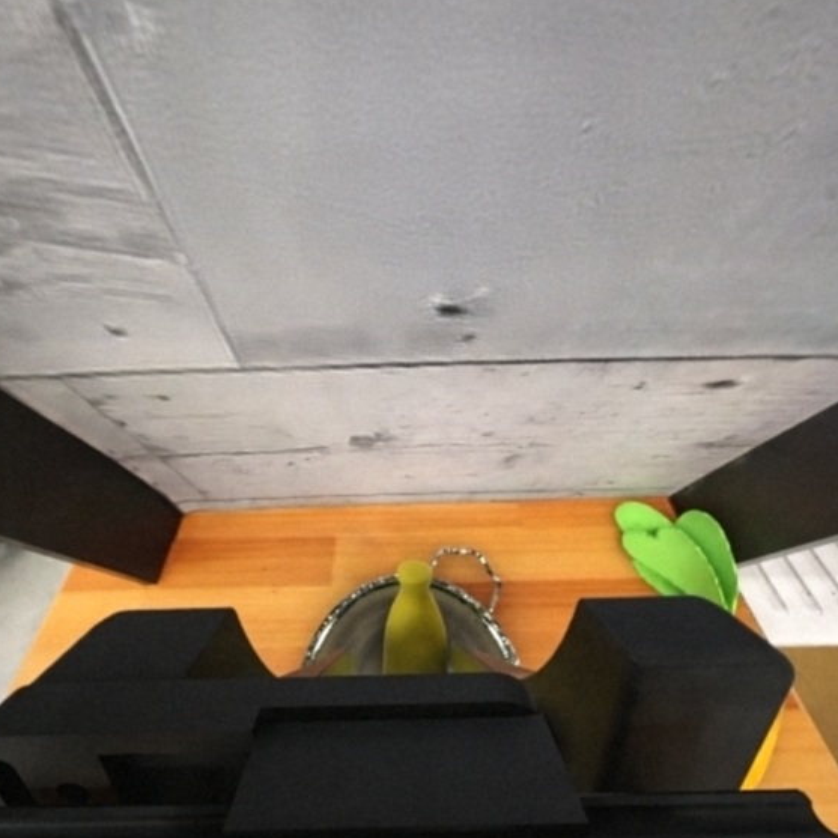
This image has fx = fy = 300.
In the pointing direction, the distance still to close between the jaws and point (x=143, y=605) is 3.6 centimeters.
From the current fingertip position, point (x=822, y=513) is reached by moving 17.9 centimeters to the right, 6.3 centimeters up and 1.1 centimeters forward.
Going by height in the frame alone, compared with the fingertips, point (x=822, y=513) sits higher.
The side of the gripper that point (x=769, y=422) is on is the right.
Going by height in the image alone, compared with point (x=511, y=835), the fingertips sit higher.
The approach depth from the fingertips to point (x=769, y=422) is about 2.8 centimeters.
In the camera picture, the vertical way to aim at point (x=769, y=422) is up.
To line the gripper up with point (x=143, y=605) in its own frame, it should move 14.9 centimeters to the left and 1.1 centimeters down.
